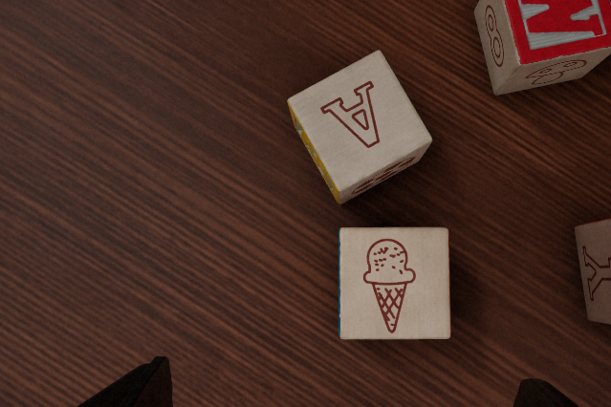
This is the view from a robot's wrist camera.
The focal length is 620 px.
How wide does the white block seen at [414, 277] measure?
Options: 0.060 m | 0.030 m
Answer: 0.030 m
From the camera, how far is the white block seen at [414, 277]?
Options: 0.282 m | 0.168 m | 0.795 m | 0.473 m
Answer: 0.168 m
